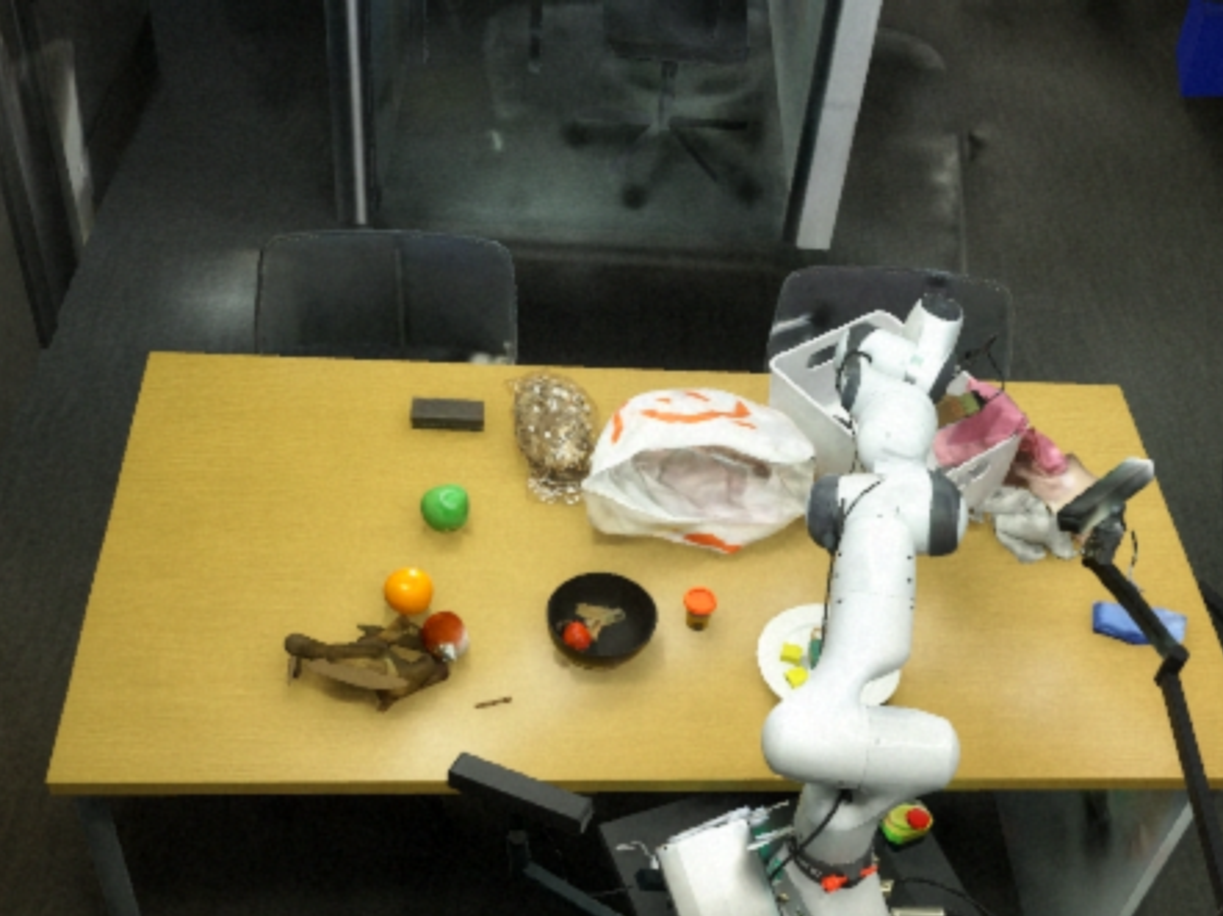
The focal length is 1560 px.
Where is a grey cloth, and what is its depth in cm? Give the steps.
Location: (1025, 527)
Edges: (990, 495), (1062, 558)
Apparent size = √((1062 - 990)² + (558 - 495)²) = 96 px
Real size ≈ 16.7 cm
Depth = focal length · real size / apparent size = 1560 · 16.7 / 96 = 271.4 cm
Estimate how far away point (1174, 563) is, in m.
2.711
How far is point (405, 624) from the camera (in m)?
2.334
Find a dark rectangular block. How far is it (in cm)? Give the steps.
Location: (471, 410)
Edges: (409, 412), (483, 416)
Apparent size = √((483 - 409)² + (416 - 412)²) = 74 px
Real size ≈ 12.7 cm
Depth = focal length · real size / apparent size = 1560 · 12.7 / 74 = 267.7 cm
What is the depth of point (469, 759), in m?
1.857
